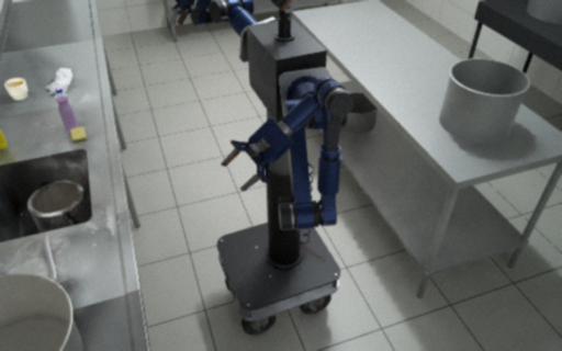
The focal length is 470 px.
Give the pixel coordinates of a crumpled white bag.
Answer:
[64, 82]

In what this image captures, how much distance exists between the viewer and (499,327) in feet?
8.121

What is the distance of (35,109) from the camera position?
8.020 feet

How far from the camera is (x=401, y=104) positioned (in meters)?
2.462

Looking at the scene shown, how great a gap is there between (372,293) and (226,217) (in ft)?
3.473

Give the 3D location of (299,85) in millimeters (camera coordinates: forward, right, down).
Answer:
(1486, 58, -288)

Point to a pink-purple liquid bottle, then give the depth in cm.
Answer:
(65, 108), 220.9 cm

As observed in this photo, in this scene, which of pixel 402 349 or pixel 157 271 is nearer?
pixel 402 349

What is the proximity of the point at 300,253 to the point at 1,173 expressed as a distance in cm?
144.3

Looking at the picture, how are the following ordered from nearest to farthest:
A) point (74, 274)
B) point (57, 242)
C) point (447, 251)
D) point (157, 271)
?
point (74, 274)
point (57, 242)
point (447, 251)
point (157, 271)

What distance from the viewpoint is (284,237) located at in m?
2.175

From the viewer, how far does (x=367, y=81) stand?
8.680 feet

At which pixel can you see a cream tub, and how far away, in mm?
[18,85], 2540 mm

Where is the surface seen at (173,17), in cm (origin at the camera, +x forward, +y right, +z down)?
(190.2, -43.5, -64.5)

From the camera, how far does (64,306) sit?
1.419 metres

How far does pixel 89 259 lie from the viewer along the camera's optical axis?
169.1cm

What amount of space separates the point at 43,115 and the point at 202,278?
1.226m

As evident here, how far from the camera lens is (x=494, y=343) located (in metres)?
2.405

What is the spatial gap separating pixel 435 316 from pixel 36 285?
1970mm

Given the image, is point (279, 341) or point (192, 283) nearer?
point (279, 341)
